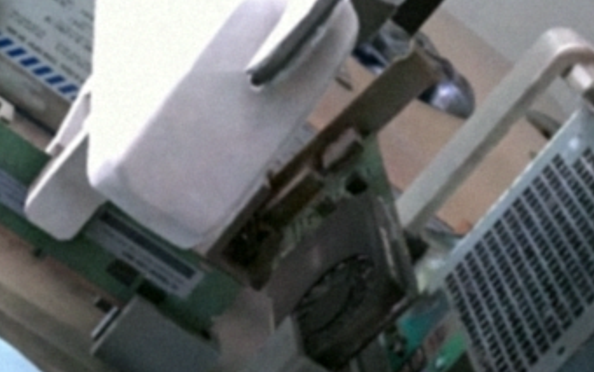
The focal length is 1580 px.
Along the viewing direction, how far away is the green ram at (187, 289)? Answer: 20.2 in
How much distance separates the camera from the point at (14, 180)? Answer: 19.4 in
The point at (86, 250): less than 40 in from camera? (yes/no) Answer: Yes
